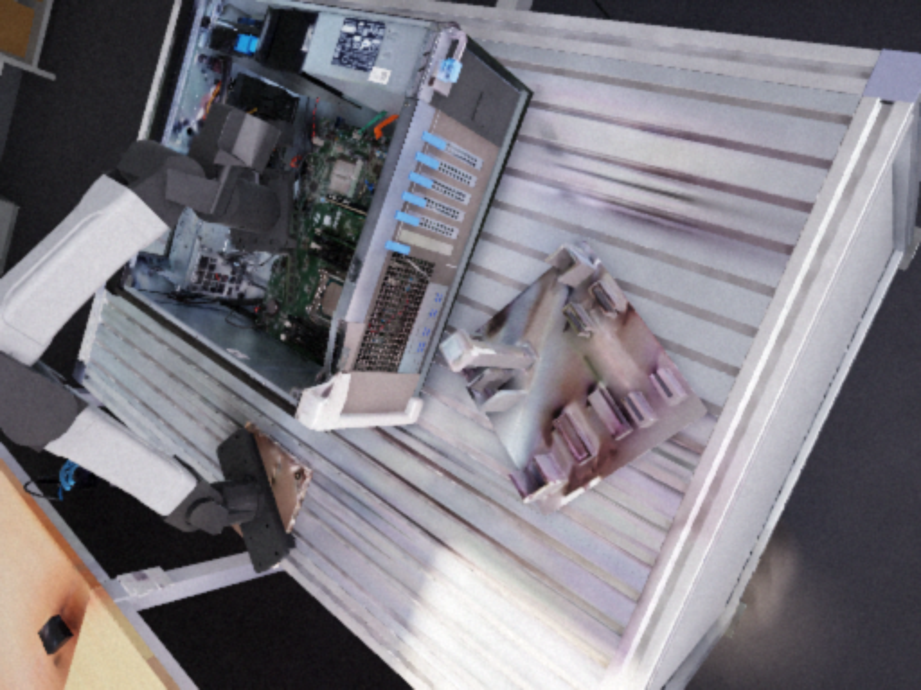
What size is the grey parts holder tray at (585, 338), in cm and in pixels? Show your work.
Real size ≈ 22.0 cm
Edges: (507, 304), (623, 466)
Size in the image = √((623 − 507)² + (466 − 304)²) = 199 px
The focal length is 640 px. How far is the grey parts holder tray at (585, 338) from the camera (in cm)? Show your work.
Distance from the camera = focal length × real size ÷ size in the image = 640 × 22.0 ÷ 199 = 70.8 cm
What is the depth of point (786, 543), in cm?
128.1
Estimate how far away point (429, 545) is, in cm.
78.3
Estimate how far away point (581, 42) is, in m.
0.713
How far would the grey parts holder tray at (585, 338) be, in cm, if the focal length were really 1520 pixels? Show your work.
Distance from the camera = focal length × real size ÷ size in the image = 1520 × 22.0 ÷ 199 = 168.0 cm
